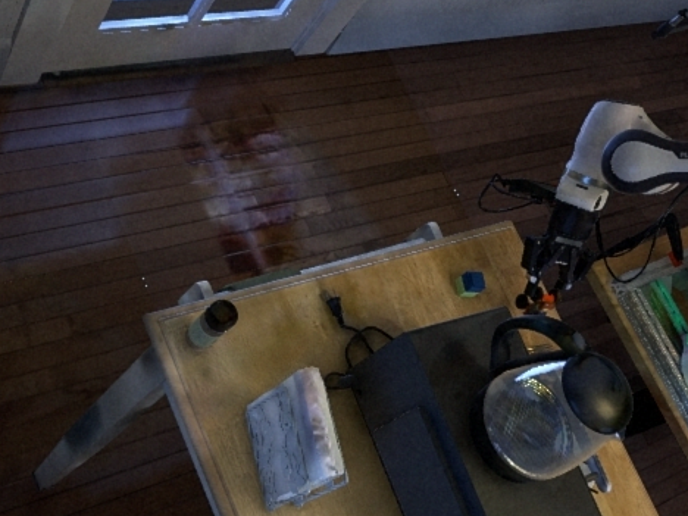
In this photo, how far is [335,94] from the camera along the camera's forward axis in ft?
10.404

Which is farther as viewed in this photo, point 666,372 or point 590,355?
point 666,372

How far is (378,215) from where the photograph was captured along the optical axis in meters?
3.042

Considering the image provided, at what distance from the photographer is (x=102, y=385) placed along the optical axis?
7.789 feet

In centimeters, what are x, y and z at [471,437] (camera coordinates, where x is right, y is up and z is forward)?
(17.9, -25.3, 142.3)

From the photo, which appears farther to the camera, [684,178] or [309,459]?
[684,178]

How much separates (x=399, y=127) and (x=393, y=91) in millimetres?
135

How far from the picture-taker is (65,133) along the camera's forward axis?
8.620 ft

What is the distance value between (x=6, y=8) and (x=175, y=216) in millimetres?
680

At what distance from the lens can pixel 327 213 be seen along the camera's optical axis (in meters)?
2.945

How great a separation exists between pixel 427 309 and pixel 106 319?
1.009 metres

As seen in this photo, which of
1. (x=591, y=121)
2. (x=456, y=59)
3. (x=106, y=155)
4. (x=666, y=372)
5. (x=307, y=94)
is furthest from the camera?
(x=456, y=59)

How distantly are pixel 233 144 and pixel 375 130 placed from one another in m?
0.522

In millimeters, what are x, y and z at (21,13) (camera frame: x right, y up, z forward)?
(-762, 577, 2365)

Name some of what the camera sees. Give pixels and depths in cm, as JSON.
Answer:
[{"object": "black toaster oven", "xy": [416, 459], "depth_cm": 145.7}]

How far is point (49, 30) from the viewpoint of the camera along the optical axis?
244.8 centimetres

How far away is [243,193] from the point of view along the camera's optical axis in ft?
9.279

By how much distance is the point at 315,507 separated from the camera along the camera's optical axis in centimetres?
148.6
